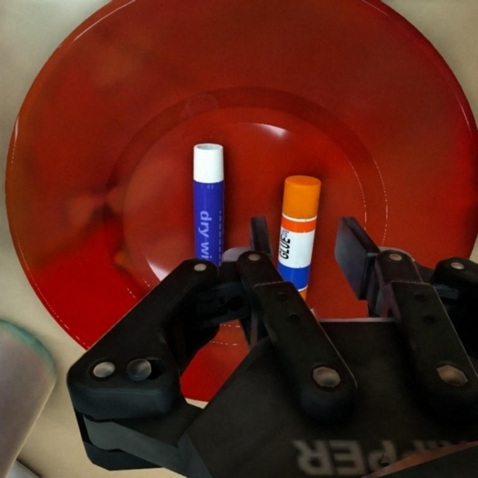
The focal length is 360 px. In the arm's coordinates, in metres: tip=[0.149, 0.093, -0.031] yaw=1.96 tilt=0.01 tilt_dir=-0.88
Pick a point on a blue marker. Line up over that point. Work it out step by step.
Blue marker: pixel (214, 192)
Where the gripper would land: (291, 209)
Offset right in the image ~ -0.042 m
Offset up in the image ~ 0.010 m
Image right, in the arm's axes = (cos(yaw), sin(yaw)) = (cos(1.96), sin(1.96)) = (-0.379, 0.925)
Image up, in the arm's axes = (-sin(yaw), cos(yaw)) = (-0.925, -0.379)
Move = offset right * image right + offset up * image up = -0.042 * (-0.379, 0.925) + 0.010 * (-0.925, -0.379) = (0.007, -0.043) m
Target = tip + move = (0.149, 0.093) + (0.007, -0.043) = (0.156, 0.050) m
Distance to move = sqrt(0.007**2 + (-0.043)**2) = 0.044 m
Lined up already (within 0.02 m)? 0.044 >= 0.02, so no
